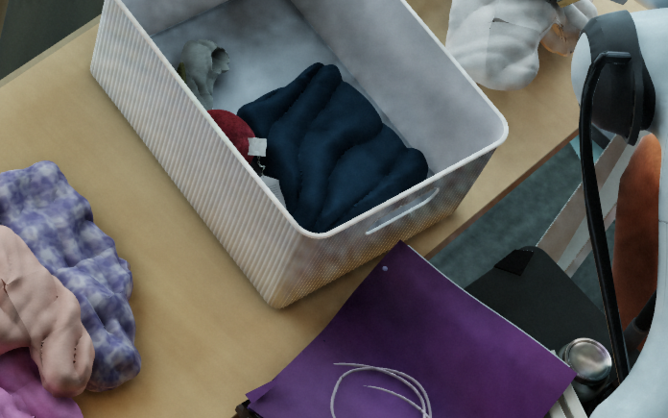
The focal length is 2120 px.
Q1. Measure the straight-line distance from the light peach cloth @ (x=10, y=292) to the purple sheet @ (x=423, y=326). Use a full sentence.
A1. A string stretched from the light peach cloth @ (x=10, y=292) to the purple sheet @ (x=423, y=326) would measure 0.44 meters.

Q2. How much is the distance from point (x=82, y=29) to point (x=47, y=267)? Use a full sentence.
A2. The direct distance between point (x=82, y=29) and point (x=47, y=267) works out to 0.34 meters.

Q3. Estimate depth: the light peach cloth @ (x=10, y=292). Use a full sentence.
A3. The light peach cloth @ (x=10, y=292) sits 2.07 meters from the camera.

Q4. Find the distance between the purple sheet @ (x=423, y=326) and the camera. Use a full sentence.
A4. From the look of it, the purple sheet @ (x=423, y=326) is 2.21 meters from the camera.

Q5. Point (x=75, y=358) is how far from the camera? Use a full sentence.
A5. The distance from the camera to point (x=75, y=358) comes out to 2.08 meters.

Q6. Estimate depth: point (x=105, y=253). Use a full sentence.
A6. Seen from the camera, point (x=105, y=253) lies at a depth of 2.19 meters.

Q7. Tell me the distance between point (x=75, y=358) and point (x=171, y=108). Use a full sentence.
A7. The distance separating point (x=75, y=358) and point (x=171, y=108) is roughly 0.30 meters.

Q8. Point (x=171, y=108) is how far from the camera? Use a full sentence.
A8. The photo places point (x=171, y=108) at a depth of 2.22 meters.

